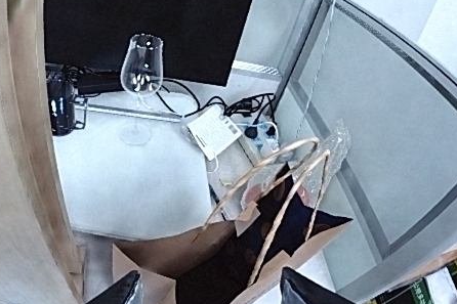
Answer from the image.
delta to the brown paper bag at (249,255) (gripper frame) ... Right: 7.2 centimetres, down: 17.7 centimetres, forward: 28.2 centimetres
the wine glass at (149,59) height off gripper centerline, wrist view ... Up: 11.3 centimetres
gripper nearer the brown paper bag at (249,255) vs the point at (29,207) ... The point at (29,207)
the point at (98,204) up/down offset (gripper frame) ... Down: 13.4 centimetres
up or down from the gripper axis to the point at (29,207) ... Down
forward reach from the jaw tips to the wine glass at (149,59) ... 40.5 centimetres
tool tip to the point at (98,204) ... 42.8 centimetres
